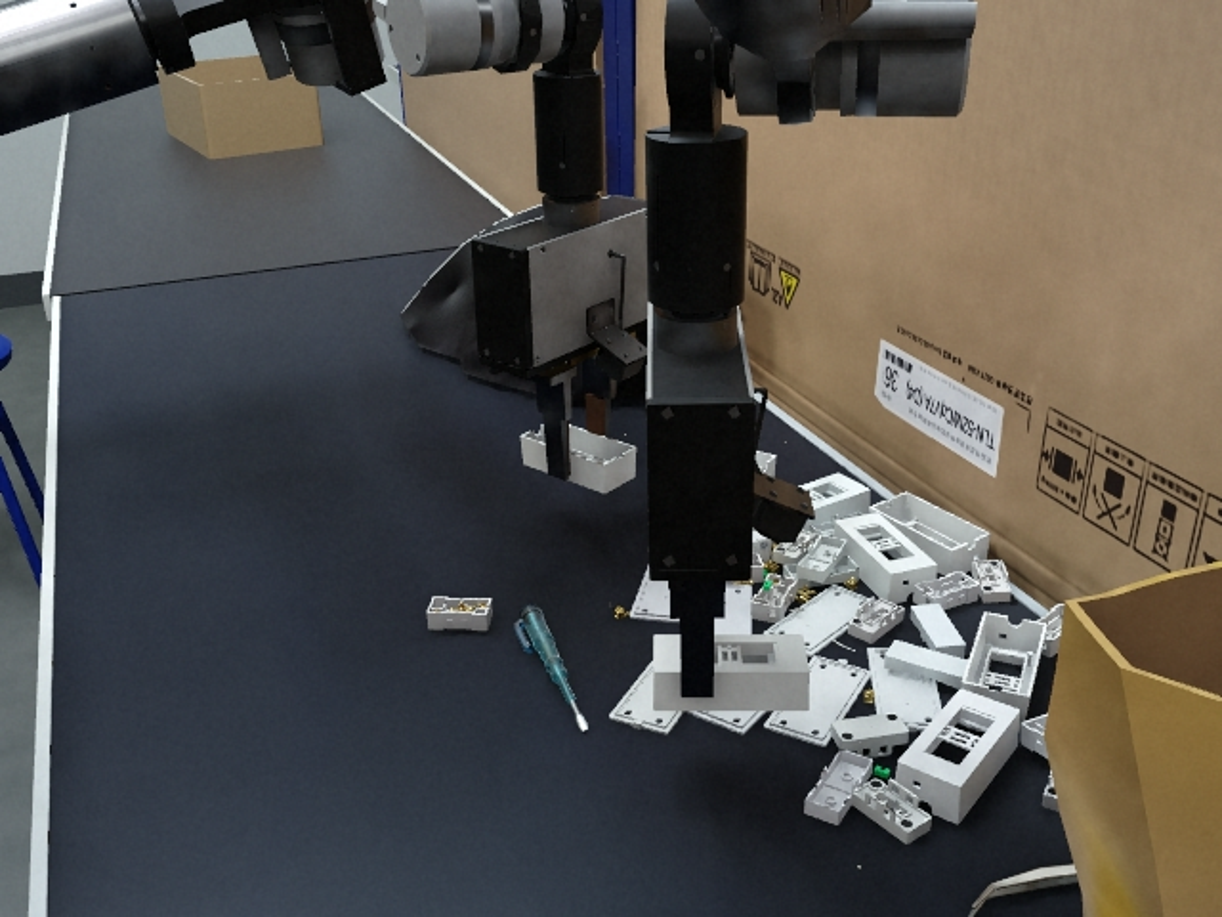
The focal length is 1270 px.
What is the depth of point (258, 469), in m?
1.021
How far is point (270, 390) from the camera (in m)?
1.174
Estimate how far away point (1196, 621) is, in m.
0.481
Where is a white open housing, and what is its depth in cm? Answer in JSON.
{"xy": [1028, 644], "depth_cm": 75.6}
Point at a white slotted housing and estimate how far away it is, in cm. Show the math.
Position in the image: (946, 784)
Endpoints: (928, 724), (994, 776)
Size in the image = sqrt((994 - 928)^2 + (776 - 724)^2) = 84 px
Real size: about 4.2 cm
Depth = focal length * real size / size in the image = 1270 * 4.2 / 84 = 63.5 cm
